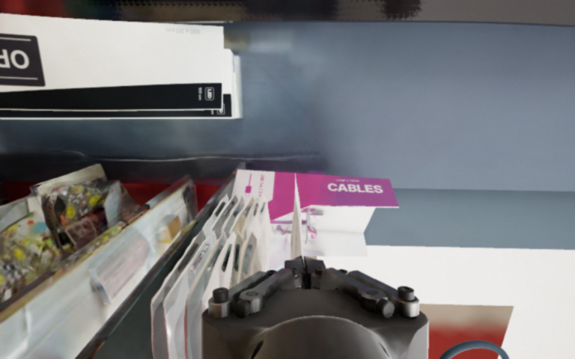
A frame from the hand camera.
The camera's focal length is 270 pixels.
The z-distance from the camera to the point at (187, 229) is 46.8 cm.
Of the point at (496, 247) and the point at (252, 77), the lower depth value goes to the point at (252, 77).
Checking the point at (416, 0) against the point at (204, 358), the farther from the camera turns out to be the point at (416, 0).
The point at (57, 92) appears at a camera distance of 67.1 cm.
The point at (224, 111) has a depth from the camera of 82.9 cm.
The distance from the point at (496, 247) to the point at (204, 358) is 139.5 cm.
